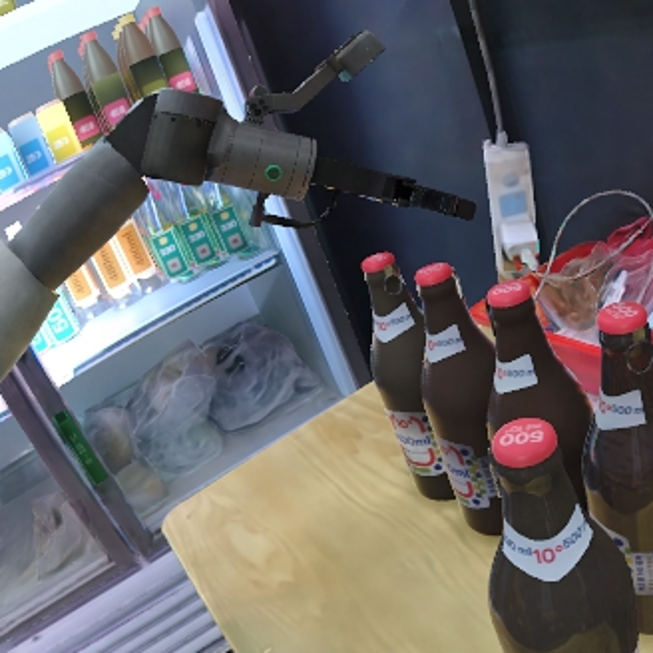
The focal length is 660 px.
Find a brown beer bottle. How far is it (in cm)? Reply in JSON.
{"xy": [552, 618], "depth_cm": 28.3}
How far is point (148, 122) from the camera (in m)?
0.517
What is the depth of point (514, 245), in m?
0.737
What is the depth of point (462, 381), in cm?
47.5
